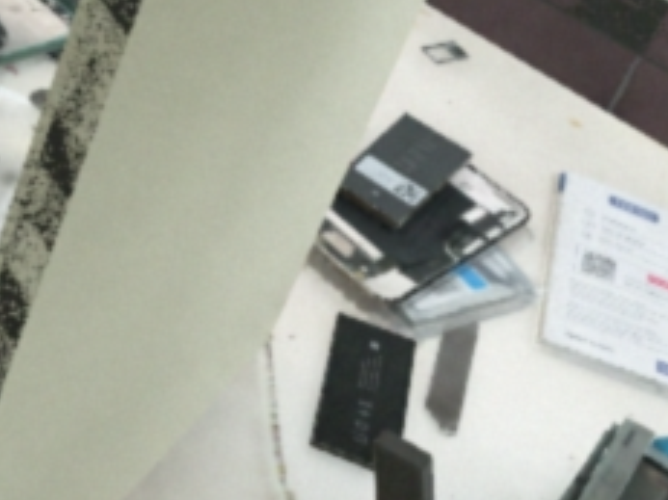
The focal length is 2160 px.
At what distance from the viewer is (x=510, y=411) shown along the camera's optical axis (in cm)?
109.5

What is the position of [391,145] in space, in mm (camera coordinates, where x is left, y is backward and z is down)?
(-32, -1210, -58)

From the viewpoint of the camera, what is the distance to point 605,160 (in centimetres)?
131.2

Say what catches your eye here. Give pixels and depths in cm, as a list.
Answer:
- white printed packet (600,238): 123.6 cm

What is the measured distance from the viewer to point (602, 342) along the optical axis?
116.0 cm

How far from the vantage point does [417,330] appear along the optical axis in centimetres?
111.9

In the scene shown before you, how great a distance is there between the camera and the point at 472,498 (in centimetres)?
103.5

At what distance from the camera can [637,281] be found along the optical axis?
1216mm

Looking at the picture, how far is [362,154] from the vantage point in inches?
46.99

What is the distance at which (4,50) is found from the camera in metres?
1.168
